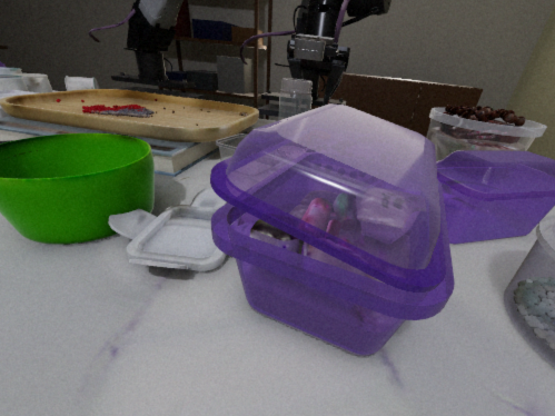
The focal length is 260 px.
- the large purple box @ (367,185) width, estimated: 84 millimetres
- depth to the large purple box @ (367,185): 85 millimetres
